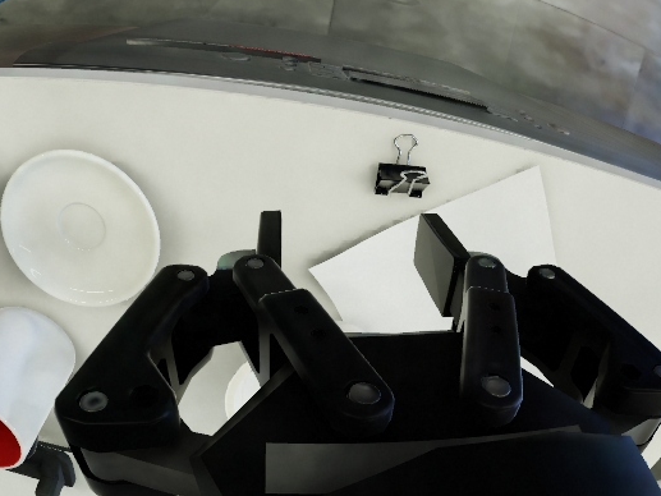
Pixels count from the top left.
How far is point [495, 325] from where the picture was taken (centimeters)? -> 9.9 centimeters
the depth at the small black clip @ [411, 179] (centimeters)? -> 29.4 centimeters
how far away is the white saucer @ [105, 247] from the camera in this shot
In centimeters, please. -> 30.3 centimeters
